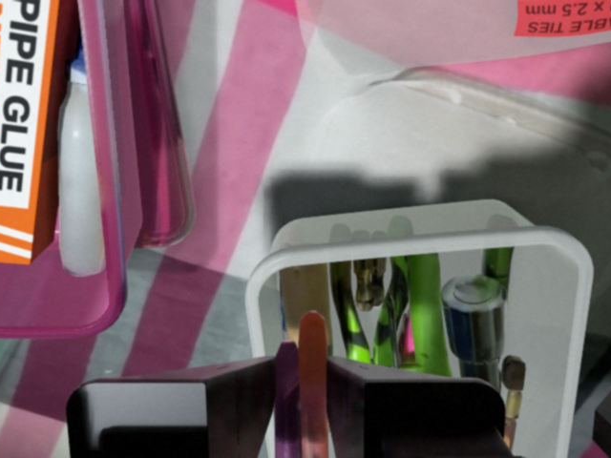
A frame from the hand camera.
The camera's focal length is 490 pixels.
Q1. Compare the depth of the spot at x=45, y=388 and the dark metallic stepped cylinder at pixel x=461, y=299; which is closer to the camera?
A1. The dark metallic stepped cylinder at pixel x=461, y=299.

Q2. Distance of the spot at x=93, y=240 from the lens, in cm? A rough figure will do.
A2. 23 cm.

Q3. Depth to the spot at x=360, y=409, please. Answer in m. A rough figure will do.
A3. 0.10 m.

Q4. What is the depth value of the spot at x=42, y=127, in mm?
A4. 200 mm.

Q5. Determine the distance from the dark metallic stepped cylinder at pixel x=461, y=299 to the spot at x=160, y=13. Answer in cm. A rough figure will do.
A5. 20 cm.

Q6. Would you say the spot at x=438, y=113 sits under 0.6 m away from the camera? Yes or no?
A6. Yes.

